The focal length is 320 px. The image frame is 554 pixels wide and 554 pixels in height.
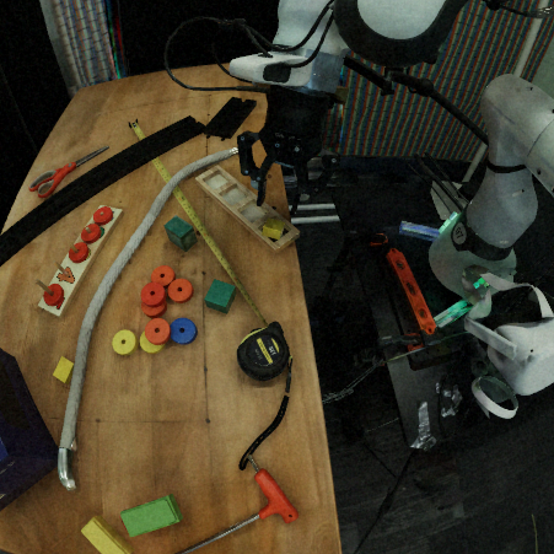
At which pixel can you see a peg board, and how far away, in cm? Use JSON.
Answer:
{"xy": [73, 283], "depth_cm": 43.8}

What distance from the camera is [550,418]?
1.119 m

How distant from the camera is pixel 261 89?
0.362 meters

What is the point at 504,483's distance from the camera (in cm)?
98.6

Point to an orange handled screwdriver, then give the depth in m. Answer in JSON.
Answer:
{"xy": [267, 482], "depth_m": 0.319}

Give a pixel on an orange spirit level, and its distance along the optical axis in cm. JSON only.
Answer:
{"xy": [413, 294], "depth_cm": 58.3}

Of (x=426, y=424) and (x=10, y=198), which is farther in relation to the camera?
(x=10, y=198)

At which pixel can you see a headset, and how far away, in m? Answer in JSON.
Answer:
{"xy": [536, 331], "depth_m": 0.362}

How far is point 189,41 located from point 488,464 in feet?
6.681

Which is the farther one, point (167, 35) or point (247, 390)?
point (167, 35)

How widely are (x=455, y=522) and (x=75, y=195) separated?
1679 millimetres

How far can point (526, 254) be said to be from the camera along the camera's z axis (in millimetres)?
691

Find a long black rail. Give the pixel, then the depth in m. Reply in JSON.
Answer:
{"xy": [6, 243], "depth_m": 0.468}

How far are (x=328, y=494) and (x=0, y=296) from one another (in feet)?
2.005

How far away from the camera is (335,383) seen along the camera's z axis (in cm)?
115.0

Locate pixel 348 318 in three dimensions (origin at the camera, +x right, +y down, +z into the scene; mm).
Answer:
(311, 182, 1382)

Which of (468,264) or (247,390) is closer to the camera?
(247,390)

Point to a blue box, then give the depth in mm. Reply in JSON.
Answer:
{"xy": [21, 388], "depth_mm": 341}

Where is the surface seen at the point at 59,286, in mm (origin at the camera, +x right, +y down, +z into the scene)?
(-336, 15, 423)

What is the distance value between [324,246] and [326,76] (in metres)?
1.271

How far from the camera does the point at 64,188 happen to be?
53.7 cm

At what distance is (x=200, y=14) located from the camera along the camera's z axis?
78.4 cm

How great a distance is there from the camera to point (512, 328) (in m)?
0.382
